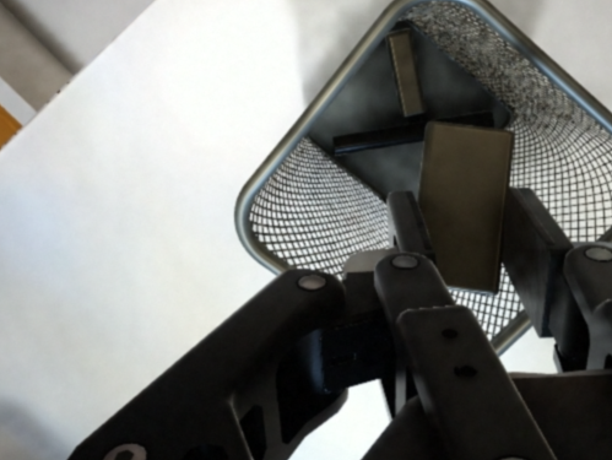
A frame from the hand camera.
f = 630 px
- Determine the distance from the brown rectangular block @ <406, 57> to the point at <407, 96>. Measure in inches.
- 0.7in
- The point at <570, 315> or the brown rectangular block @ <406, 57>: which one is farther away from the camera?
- the brown rectangular block @ <406, 57>
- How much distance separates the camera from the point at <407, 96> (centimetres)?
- 27.1cm
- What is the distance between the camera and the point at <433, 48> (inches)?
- 10.7in
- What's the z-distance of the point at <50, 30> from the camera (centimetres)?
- 41.4cm
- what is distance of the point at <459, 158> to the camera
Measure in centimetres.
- 16.8cm
